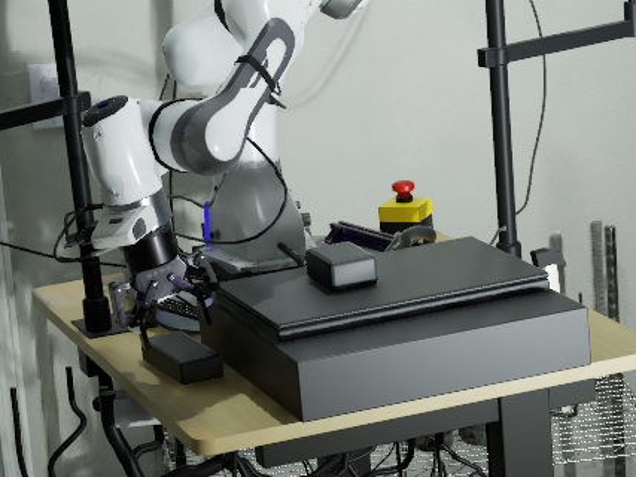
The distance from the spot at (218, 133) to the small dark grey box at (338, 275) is 0.9 feet.
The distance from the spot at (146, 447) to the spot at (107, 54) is 4.1 feet.
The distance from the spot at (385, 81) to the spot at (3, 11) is 2.4 feet.
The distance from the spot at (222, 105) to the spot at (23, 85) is 4.6 feet.
